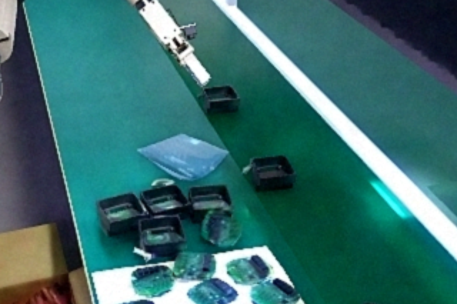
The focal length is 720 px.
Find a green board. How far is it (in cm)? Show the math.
Position in the image: (147, 281)
Edges: (133, 285), (174, 278)
Size in pixels = sqrt((174 - 133)^2 + (285 - 278)^2) = 42 px
Actual size ≈ 8.0 cm
Depth = focal length * actual size / size in pixels = 720 * 8.0 / 42 = 137.1 cm
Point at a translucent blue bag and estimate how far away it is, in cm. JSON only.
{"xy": [184, 166], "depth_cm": 171.1}
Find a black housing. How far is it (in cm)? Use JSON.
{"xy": [112, 224], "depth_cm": 150.2}
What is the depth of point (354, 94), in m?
2.133
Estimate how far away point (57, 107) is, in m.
2.068
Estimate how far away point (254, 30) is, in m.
2.544
